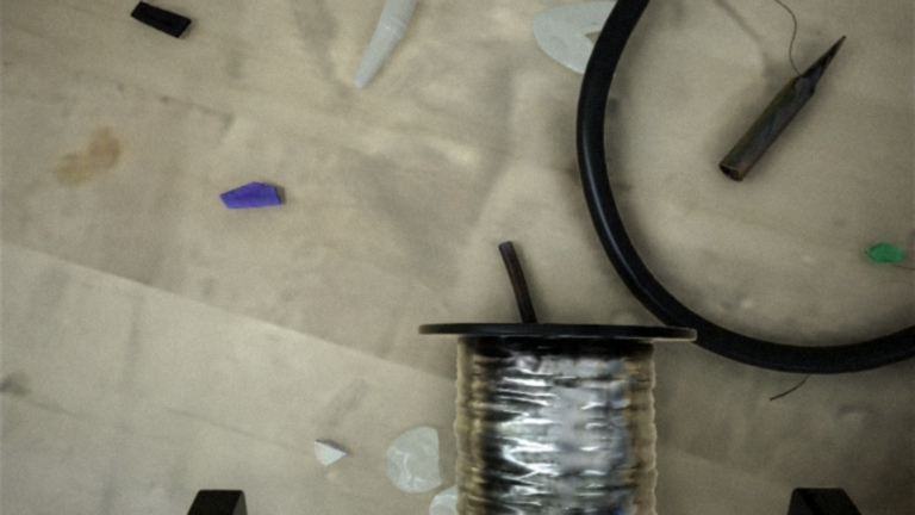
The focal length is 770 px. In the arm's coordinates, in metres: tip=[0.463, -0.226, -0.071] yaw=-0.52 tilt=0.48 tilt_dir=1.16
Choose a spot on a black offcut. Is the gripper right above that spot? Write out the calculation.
Black offcut: at (169, 23)
Where the gripper would land: (512, 482)
Offset right in the picture ≈ -0.085 m
Offset up in the picture ≈ 0.106 m
Picture right, in the arm's axes = (cos(yaw), sin(yaw)) = (cos(-0.52), sin(-0.52)) = (0.868, -0.497)
Picture up, in the arm's axes = (-sin(yaw), cos(yaw)) = (0.497, 0.868)
Move = offset right × picture right + offset up × picture up = -0.085 × (0.868, -0.497) + 0.106 × (0.497, 0.868) = (-0.021, 0.134) m
Goal = tip + move = (0.463, -0.226) + (-0.021, 0.134) = (0.442, -0.092) m
Length of the move = √((-0.021)² + 0.134²) = 0.136 m
Lined up (within 0.02 m)? 0.136 ≥ 0.02, so no
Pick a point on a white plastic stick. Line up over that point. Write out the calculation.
White plastic stick: at (404, 10)
Where the gripper would land: (512, 482)
Offset right in the picture ≈ -0.025 m
Offset up in the picture ≈ 0.106 m
Picture right, in the arm's axes = (cos(yaw), sin(yaw)) = (cos(-0.52), sin(-0.52)) = (0.868, -0.497)
Picture up, in the arm's axes = (-sin(yaw), cos(yaw)) = (0.497, 0.868)
Move = offset right × picture right + offset up × picture up = -0.025 × (0.868, -0.497) + 0.106 × (0.497, 0.868) = (0.031, 0.104) m
Goal = tip + move = (0.463, -0.226) + (0.031, 0.104) = (0.494, -0.122) m
Length of the move = √(0.031² + 0.104²) = 0.109 m
Lined up already (within 0.02 m)? 0.109 ≥ 0.02, so no
